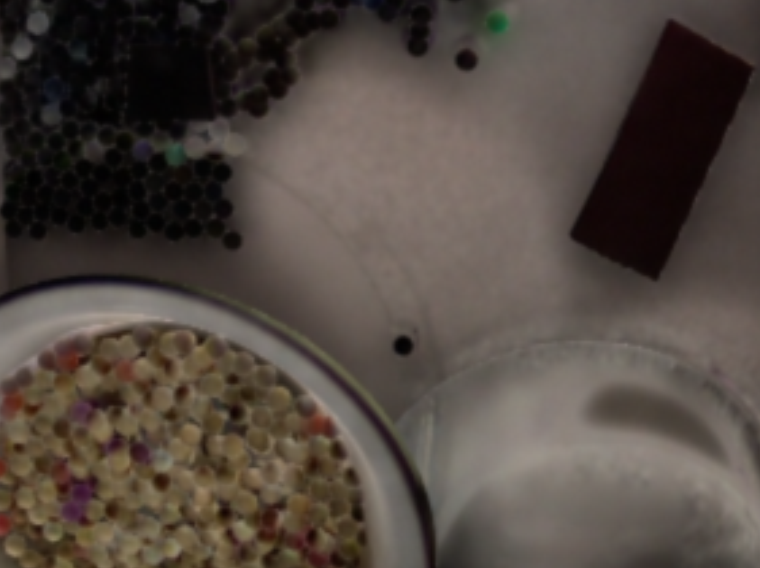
How long is the dark brown strip at x=647, y=142 in actual size? Answer in a sentence.
Answer: At its longest, the dark brown strip at x=647, y=142 measures roughly 52 mm.
distance camera the dark brown strip at x=647, y=142
Answer in a sentence.
Answer: The camera is separated from the dark brown strip at x=647, y=142 by 167 mm.
